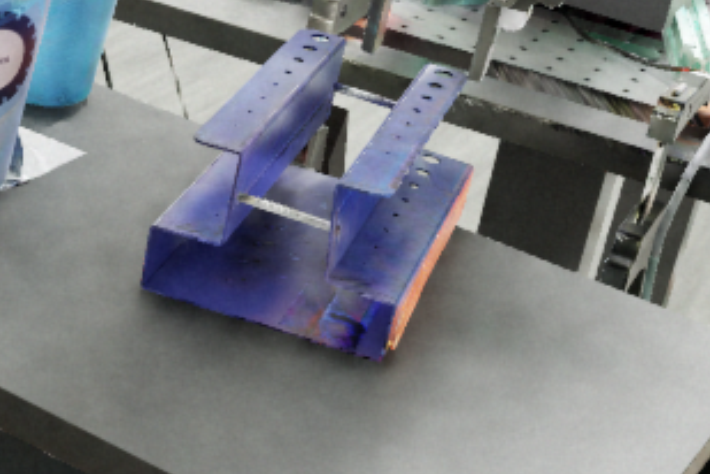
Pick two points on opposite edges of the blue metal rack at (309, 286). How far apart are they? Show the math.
Real size ≈ 12.5 cm
Edge pixels: (218, 154), (452, 227)
Apparent size = √((452 − 218)² + (227 − 154)²) = 245 px
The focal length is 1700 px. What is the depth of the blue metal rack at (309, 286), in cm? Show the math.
Distance from the camera = focal length × real size / apparent size = 1700 × 12.5 / 245 = 86.7 cm
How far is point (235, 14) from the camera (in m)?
1.159
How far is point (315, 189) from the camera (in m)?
0.939
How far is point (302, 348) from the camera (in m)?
0.785
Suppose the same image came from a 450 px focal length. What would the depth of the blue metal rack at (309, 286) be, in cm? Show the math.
Distance from the camera = focal length × real size / apparent size = 450 × 12.5 / 245 = 23.0 cm
